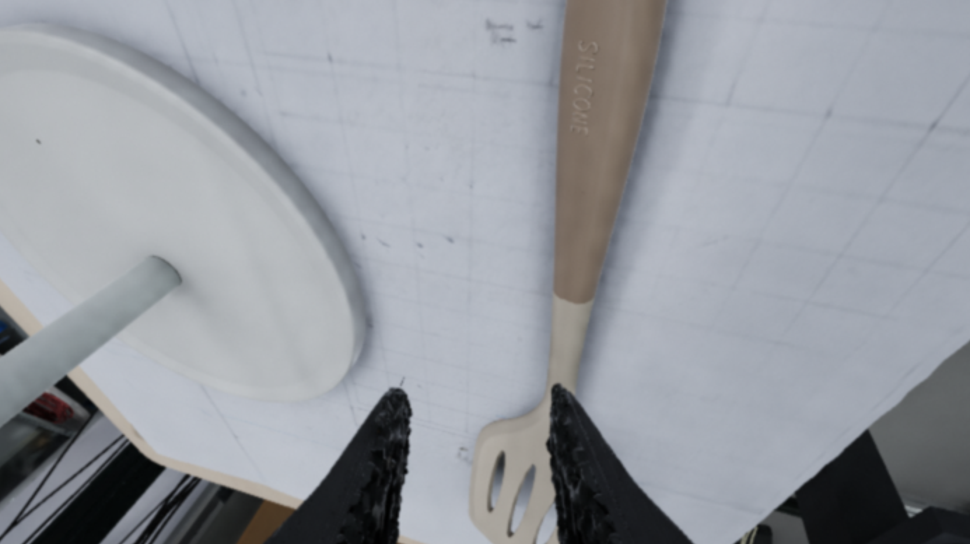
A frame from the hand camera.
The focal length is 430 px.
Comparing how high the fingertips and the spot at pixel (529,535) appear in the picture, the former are higher.
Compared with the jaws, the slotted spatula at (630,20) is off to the right.
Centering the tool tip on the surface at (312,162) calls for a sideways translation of 6 cm left.
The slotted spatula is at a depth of 9 cm.
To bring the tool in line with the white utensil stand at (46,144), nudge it left.
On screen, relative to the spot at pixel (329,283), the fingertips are lower.
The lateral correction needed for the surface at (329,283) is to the left.
